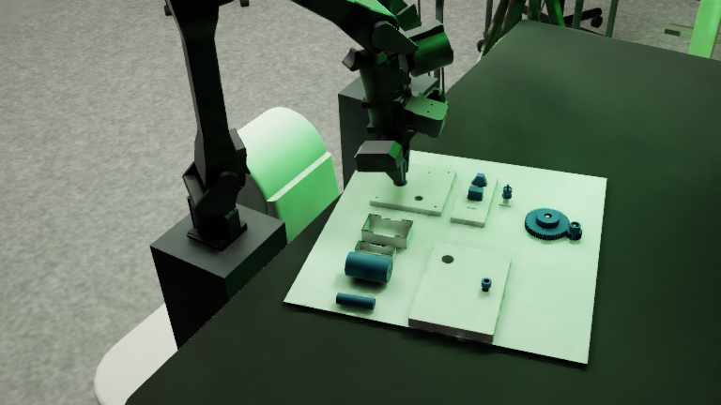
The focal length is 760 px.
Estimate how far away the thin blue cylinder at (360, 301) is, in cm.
96.9
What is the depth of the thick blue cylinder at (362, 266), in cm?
98.2
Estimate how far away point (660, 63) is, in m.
1.48
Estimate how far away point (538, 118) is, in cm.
133.6
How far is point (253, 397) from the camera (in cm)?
87.9
